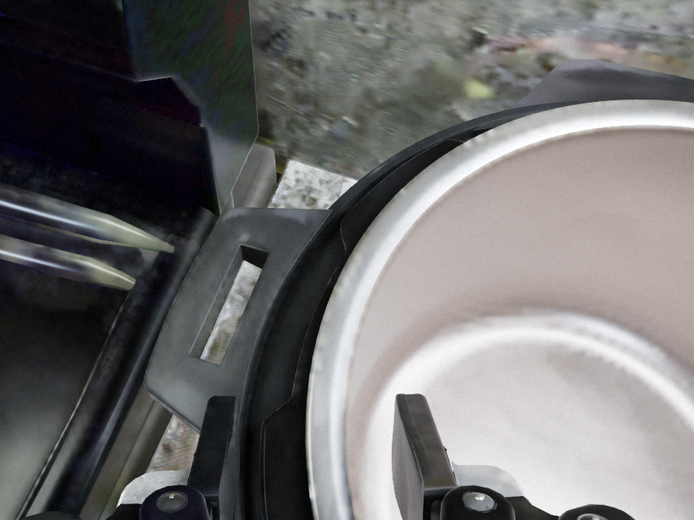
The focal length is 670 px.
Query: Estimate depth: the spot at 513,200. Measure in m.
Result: 0.226 m
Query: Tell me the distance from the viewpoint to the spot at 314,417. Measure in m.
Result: 0.158 m
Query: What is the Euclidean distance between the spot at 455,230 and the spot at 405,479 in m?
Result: 0.099 m
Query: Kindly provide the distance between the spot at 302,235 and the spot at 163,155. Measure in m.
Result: 0.142 m
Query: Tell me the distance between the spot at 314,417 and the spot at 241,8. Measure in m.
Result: 0.202 m
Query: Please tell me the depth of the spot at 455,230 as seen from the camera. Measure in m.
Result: 0.223 m
